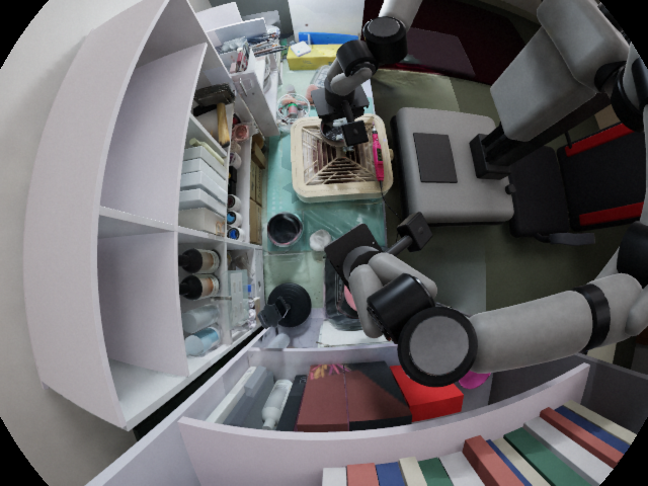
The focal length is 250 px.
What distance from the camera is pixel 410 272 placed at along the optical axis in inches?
9.71

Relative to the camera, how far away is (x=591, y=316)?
0.395 ft

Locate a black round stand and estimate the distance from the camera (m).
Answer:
(285, 299), 0.606 m

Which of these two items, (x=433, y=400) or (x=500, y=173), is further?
(x=500, y=173)

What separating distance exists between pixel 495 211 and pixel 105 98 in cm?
109.0

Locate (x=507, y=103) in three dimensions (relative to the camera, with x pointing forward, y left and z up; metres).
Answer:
(0.438, -0.449, 0.340)

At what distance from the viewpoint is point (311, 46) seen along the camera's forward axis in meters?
0.620

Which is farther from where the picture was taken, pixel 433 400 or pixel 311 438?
pixel 433 400

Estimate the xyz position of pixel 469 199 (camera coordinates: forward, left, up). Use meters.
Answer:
(0.819, -0.536, 0.159)

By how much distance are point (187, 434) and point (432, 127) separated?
1079 mm

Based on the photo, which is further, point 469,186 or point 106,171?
point 469,186

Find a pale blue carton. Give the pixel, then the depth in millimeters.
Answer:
[185, 200], 308 millimeters

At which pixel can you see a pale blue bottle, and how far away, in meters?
[203,342], 0.322 meters

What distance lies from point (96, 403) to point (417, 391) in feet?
1.233

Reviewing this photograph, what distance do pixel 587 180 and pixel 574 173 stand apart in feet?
0.303

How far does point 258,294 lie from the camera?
57.4 cm

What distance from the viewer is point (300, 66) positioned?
659mm

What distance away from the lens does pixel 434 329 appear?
0.169 m

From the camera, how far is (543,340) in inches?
5.30

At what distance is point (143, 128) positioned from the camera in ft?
0.875
